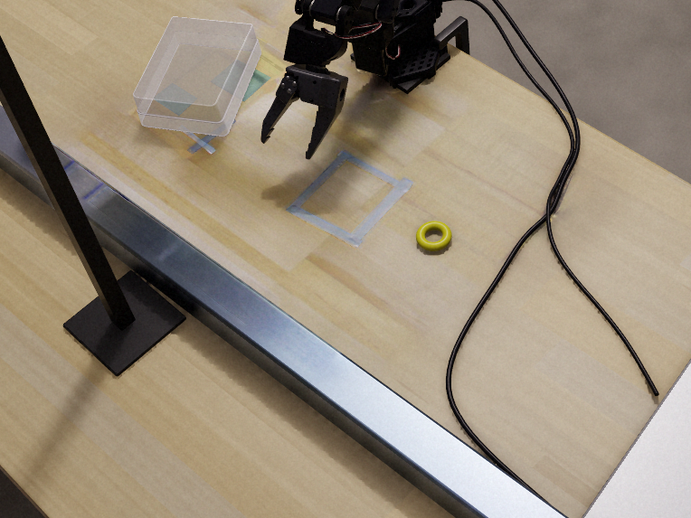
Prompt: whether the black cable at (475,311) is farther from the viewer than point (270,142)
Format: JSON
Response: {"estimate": false}

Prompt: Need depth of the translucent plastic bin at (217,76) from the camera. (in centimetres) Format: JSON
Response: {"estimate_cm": 148}

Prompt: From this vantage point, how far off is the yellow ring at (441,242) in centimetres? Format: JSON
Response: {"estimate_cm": 133}

